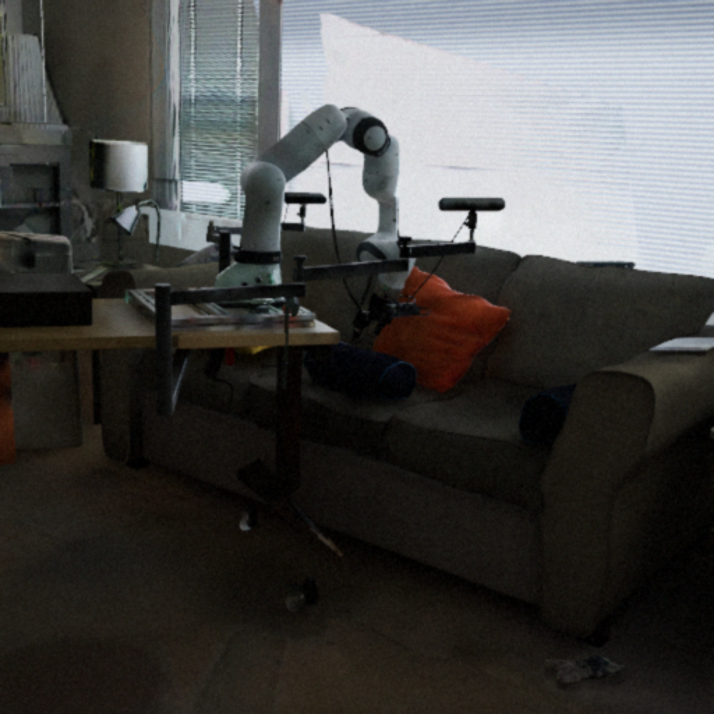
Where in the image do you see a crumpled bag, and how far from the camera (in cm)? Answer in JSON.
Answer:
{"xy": [598, 665], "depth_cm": 247.1}

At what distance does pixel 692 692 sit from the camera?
242.7cm

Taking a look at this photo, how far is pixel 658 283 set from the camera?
3.002m

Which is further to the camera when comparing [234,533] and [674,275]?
[234,533]

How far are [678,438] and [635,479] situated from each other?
19.1cm

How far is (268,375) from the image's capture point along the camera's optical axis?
332.8cm

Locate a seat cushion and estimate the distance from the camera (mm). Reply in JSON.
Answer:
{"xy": [491, 463], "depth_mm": 2676}

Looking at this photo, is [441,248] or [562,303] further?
[562,303]

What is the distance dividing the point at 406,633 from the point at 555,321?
1.131 m

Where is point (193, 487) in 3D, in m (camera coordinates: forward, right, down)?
(3.621, -0.618, 0.492)

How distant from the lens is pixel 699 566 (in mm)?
3132

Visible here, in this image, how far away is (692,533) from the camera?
3129 mm

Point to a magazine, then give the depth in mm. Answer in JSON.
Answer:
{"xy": [692, 343], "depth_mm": 2728}

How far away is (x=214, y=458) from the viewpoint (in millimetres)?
3468

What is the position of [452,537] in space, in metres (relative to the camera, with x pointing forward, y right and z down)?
(2.857, 0.284, 0.537)

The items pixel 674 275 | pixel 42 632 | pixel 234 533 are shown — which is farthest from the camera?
pixel 234 533

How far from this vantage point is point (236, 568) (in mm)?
2989

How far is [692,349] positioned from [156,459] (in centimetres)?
202.6

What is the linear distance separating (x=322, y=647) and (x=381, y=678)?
204 mm

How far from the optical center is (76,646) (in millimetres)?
2519
